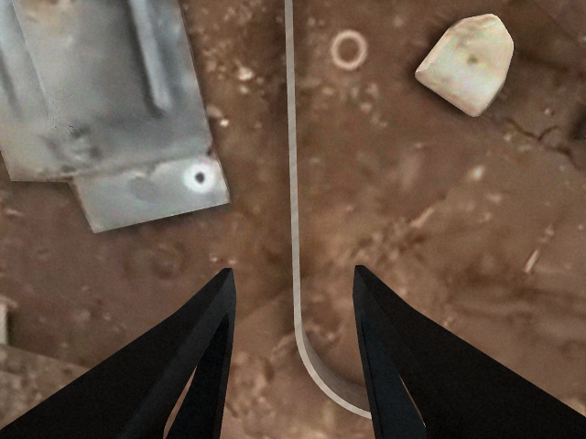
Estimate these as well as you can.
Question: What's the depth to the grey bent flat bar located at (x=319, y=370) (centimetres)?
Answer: 16.4 cm

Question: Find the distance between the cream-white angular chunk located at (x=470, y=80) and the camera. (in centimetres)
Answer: 14.7 cm

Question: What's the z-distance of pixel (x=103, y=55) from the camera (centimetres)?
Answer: 13.8 cm

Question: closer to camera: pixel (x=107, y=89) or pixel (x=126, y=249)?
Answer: pixel (x=107, y=89)

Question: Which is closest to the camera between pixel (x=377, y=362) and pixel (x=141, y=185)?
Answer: pixel (x=377, y=362)

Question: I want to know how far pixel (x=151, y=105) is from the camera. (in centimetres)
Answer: 15.0 cm

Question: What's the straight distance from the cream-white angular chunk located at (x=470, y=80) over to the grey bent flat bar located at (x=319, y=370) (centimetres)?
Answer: 14.4 cm

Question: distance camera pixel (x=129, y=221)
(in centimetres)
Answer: 16.3 cm

